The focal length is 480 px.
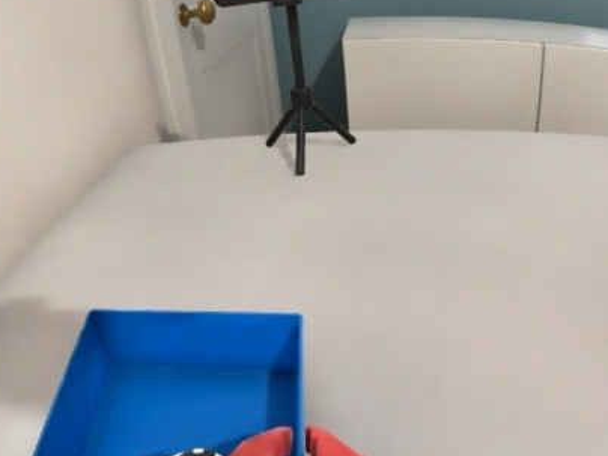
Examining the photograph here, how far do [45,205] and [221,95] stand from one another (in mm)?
660

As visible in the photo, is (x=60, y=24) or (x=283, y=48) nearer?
(x=60, y=24)

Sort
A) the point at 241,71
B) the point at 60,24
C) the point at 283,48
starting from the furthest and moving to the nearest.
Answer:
1. the point at 283,48
2. the point at 241,71
3. the point at 60,24

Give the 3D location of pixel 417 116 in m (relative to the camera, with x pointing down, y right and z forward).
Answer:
(-0.285, 0.288, 1.171)

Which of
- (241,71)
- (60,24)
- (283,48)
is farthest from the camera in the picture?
(283,48)

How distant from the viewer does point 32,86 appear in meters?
0.442

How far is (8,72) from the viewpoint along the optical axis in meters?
0.403

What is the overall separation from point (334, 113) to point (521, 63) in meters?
0.752

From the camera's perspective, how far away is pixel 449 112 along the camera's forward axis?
115.1cm

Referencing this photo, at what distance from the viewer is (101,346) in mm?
231

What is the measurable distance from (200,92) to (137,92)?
245 mm

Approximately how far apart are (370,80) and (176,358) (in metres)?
1.025

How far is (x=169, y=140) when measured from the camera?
79.9 centimetres

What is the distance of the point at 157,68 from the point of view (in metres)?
0.730

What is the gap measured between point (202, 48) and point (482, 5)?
0.988m

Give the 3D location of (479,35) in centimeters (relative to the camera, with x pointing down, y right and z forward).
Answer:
(-48.8, 43.8, 108.2)

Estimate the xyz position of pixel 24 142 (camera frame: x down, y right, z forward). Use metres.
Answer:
(-0.095, -0.290, 0.435)

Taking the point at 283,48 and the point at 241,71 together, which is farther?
the point at 283,48

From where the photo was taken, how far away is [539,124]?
112.3 cm

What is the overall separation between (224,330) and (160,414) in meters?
0.055

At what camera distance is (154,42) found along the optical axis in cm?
70.7

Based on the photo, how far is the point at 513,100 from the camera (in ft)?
3.620
